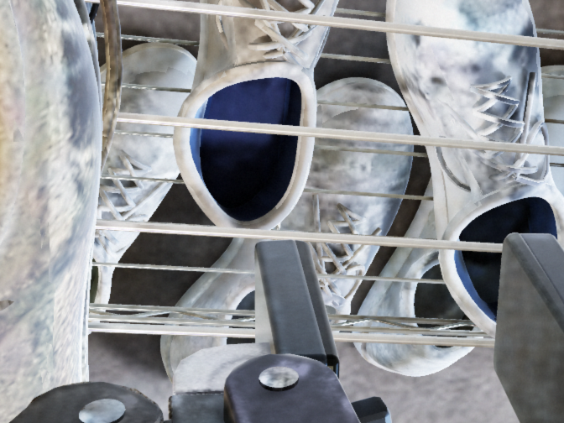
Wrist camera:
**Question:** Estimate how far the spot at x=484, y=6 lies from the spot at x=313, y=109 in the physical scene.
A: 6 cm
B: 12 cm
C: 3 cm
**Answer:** B: 12 cm

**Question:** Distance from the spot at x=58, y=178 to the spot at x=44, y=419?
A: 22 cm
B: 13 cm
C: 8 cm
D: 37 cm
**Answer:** B: 13 cm

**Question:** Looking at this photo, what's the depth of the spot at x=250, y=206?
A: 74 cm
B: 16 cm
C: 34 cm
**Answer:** A: 74 cm

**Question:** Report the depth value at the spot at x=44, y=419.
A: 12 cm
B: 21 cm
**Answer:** A: 12 cm

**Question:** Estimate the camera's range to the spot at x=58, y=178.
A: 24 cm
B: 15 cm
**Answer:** A: 24 cm

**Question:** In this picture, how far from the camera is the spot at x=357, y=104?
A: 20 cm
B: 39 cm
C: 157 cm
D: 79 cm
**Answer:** D: 79 cm

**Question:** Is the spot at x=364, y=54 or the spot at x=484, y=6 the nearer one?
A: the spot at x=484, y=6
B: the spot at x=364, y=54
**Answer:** A: the spot at x=484, y=6

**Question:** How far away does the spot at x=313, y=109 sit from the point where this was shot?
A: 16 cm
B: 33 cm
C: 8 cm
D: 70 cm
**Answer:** D: 70 cm

